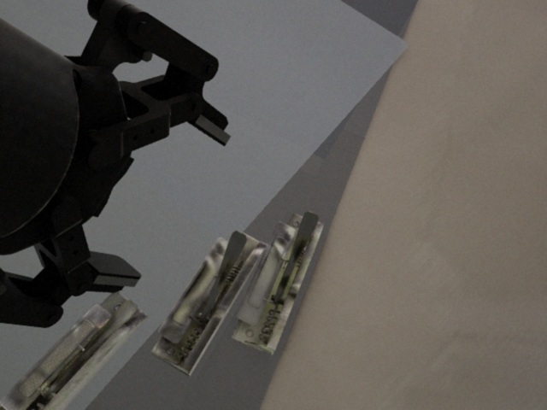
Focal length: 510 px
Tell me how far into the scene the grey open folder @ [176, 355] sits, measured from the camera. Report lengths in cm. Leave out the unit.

31.6

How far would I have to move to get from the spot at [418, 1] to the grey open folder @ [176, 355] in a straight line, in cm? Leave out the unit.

39.0

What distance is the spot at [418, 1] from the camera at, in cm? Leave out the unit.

48.9

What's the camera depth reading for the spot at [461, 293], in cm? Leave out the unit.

36.2

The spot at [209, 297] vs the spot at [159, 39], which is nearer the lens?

spot at [159, 39]

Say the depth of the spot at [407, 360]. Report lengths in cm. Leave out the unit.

33.6

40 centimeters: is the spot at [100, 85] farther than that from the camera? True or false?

false

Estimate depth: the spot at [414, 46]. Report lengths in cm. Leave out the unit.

46.2

